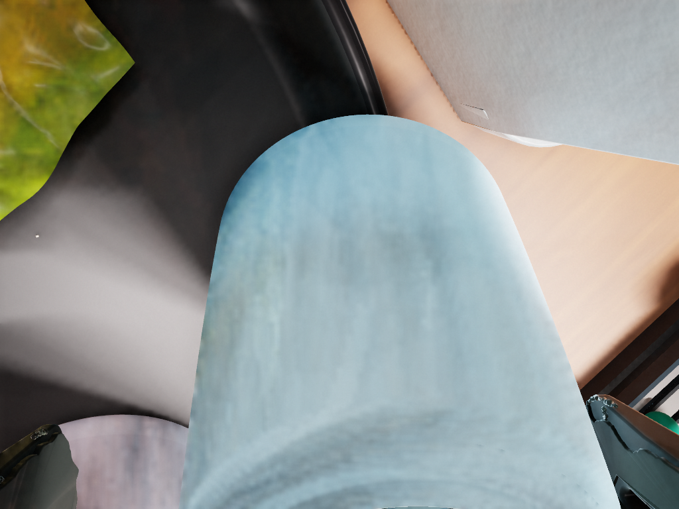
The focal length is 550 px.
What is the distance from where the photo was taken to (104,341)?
141 mm

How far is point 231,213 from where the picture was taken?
0.119 m

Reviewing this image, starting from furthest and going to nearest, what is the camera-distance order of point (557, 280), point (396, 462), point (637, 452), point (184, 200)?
1. point (557, 280)
2. point (184, 200)
3. point (637, 452)
4. point (396, 462)

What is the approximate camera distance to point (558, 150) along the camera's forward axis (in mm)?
175

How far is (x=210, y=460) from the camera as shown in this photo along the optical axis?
64 mm

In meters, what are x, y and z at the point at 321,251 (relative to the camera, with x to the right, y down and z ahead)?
(-0.003, 0.000, 0.082)

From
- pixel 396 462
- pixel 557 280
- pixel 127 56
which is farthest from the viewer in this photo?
pixel 557 280

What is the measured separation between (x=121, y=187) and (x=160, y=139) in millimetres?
14

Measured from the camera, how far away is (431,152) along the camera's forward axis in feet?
0.367

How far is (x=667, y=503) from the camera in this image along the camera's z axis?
7.1 cm

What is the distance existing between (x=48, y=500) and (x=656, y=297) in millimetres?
223

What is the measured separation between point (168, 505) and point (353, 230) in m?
0.090

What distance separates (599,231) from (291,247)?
0.149 m

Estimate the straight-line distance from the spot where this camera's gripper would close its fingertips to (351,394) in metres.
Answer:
0.040

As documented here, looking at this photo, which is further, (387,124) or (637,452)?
(387,124)

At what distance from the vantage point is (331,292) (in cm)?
7.3

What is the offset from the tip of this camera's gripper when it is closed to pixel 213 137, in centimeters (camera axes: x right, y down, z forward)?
(-2.7, -6.1, 3.5)

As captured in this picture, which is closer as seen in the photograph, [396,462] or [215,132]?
[396,462]

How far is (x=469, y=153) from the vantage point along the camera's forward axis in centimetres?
12.6

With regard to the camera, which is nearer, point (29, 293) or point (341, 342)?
point (341, 342)

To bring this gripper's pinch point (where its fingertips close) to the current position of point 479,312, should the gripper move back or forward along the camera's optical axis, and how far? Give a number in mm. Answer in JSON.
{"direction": "back", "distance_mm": 24}

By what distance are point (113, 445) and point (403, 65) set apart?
0.123 metres

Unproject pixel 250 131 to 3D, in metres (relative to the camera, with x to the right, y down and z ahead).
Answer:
(-0.021, -0.030, 0.132)

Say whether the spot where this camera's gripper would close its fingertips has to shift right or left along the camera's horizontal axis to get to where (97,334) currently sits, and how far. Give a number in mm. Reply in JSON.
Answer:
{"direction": "left", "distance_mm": 59}

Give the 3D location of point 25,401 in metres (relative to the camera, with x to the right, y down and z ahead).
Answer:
(-0.080, 0.037, 0.140)

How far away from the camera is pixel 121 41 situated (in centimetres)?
11.5
